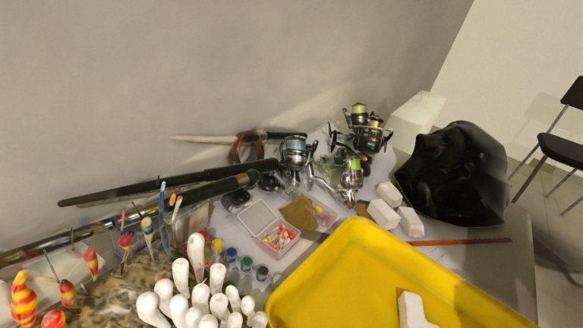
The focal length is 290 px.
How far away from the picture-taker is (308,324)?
417 millimetres

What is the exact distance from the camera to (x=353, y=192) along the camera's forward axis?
24.87 inches

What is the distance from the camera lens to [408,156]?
90.2cm

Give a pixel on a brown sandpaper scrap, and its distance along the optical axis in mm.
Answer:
[299,221], 573 mm

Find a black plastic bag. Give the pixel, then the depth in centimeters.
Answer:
[461, 156], 64.4 centimeters

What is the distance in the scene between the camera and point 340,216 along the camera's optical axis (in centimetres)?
61.8

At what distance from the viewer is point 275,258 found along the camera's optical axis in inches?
19.68

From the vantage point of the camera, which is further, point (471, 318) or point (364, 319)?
point (471, 318)

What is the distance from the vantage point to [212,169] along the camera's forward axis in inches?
20.76

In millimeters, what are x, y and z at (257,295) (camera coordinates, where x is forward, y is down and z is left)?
(440, 197, 50)

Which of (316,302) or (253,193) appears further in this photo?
(253,193)

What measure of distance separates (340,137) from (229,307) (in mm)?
645

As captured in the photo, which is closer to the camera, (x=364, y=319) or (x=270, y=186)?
(x=364, y=319)

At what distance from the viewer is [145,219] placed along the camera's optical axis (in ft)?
1.08

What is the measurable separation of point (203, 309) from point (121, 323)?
0.312ft

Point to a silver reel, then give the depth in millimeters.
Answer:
[352,182], 619 millimeters

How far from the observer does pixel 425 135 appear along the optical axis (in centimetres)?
73.7

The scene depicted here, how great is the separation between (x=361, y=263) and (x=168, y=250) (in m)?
0.33

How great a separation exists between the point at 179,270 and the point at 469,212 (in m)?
0.60

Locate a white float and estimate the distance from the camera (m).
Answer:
(219, 301), 0.306 m

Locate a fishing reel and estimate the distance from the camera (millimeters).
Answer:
(297, 159), 633 millimeters

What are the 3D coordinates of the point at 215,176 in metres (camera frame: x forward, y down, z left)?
(0.527, 0.022, 0.135)
